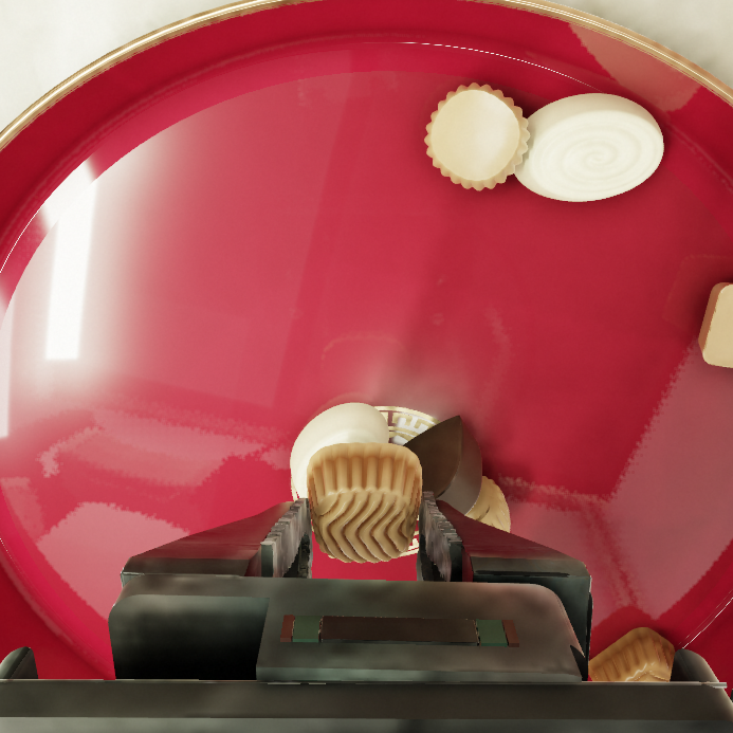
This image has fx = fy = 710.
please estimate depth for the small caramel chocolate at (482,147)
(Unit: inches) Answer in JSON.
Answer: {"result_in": 6.8}
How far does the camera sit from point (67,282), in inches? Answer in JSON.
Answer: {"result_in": 8.2}
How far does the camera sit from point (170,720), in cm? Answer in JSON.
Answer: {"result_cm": 8.7}
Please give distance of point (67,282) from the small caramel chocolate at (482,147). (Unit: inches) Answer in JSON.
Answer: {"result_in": 4.9}
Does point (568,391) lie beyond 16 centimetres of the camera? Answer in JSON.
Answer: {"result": true}
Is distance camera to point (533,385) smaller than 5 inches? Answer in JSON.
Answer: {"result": false}
